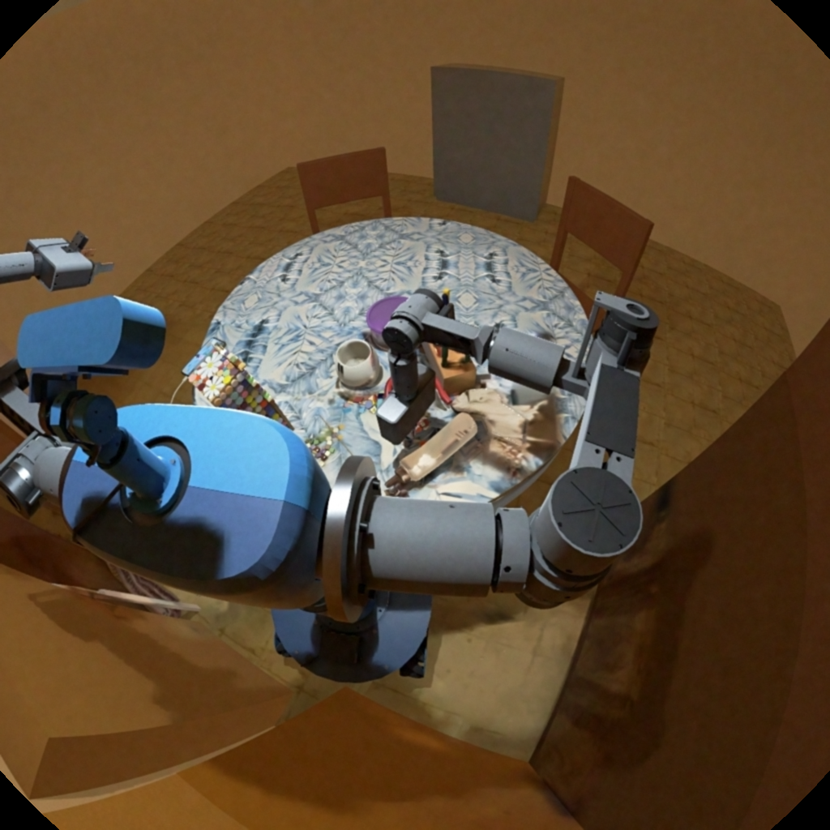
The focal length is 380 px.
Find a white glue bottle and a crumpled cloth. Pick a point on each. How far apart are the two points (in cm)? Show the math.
White glue bottle: pixel (435, 456), depth ≈ 75.5 cm
Crumpled cloth: pixel (501, 422), depth ≈ 82.0 cm
Gap in the image plane ≈ 16.4 cm
Depth gap = 82.0 − 75.5 = 6.5 cm
Total distance = √(gap in the image plane² + depth gap²) = √(16.4² + 6.5²) = 17.6 cm
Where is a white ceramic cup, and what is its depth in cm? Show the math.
Pixel: (360, 372)
Edge pixels: (354, 338), (360, 388)
Apparent size = √((360 − 354)² + (388 − 338)²) = 50 px
Real size ≈ 12.0 cm
Depth = focal length × real size / apparent size = 380 × 12.0 / 50 = 91.2 cm
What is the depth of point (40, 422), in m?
0.180
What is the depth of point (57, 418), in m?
0.174
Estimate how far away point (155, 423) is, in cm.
31.7
